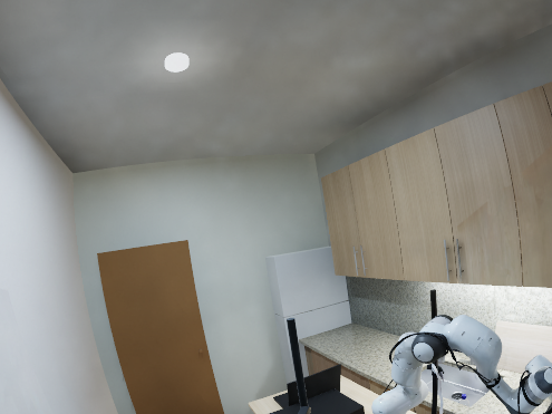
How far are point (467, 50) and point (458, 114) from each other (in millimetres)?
446

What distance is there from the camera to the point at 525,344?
4.000 ft

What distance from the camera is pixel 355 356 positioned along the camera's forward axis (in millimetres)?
2127

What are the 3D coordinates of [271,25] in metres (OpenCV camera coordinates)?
(-0.033, -0.816, 1.216)

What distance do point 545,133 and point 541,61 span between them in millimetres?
566

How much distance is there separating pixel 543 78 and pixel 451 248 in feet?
3.71

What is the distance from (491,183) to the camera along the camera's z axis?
4.108 feet

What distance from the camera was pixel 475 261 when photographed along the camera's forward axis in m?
1.36

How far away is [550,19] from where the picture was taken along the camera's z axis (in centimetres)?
93.6

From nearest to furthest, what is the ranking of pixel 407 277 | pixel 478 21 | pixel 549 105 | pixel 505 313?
pixel 549 105 → pixel 478 21 → pixel 505 313 → pixel 407 277

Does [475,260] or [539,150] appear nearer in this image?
[539,150]

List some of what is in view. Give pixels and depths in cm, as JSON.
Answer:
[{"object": "cabinet door", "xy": [519, 121], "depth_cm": 106.5}, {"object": "black rectangular panel", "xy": [323, 378], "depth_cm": 157.0}, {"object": "cupboard door", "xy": [492, 193], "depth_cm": 125.0}]

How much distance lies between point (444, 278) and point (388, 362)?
2.600ft

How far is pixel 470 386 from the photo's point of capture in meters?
1.46

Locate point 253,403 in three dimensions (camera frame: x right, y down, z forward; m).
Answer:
(-0.166, 1.263, 1.703)

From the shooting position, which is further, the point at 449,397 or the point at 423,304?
the point at 423,304

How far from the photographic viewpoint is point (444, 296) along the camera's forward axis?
74.73 inches

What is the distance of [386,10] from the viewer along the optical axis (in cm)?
113.1
